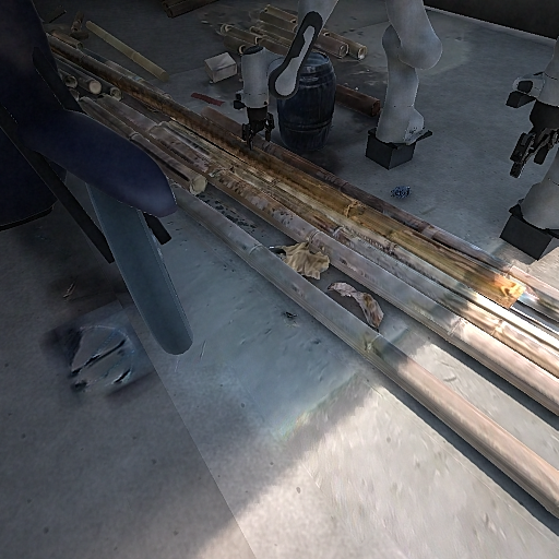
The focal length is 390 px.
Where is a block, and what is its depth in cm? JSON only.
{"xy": [222, 63], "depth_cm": 225.4}
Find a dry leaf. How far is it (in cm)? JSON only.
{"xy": [297, 262], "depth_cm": 124.0}
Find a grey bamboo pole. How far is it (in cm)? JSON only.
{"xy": [248, 248], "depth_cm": 121.8}
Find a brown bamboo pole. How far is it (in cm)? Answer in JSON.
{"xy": [258, 157], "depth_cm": 153.3}
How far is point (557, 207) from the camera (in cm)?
115.7
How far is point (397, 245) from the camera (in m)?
1.240
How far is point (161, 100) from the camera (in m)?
1.841
